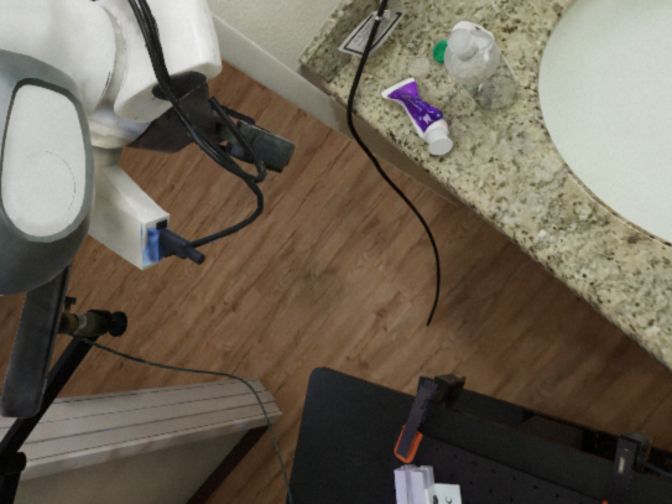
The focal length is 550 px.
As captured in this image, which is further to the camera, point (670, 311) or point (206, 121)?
point (670, 311)

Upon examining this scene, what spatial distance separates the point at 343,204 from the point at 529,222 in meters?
1.12

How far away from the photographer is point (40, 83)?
0.772 ft

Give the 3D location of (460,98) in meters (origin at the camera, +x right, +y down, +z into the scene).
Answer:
(0.167, -0.213, 0.733)

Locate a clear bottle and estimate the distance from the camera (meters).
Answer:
[480,76], 0.600 meters

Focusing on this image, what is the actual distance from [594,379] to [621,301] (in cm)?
85.0

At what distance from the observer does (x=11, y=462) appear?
2.317ft

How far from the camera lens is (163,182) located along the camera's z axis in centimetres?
218.8

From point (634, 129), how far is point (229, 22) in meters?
0.55

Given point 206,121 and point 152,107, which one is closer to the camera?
point 152,107

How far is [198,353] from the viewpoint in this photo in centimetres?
198.6

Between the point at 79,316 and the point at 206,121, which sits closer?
the point at 206,121

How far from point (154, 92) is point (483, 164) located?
19.68 inches

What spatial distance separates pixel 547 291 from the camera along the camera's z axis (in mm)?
1450

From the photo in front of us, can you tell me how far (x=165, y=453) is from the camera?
1.45 m

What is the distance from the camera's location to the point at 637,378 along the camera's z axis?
134.4 cm

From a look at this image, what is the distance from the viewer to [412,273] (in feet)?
5.34

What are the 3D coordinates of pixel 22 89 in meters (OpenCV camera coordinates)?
(-0.140, -0.073, 0.227)
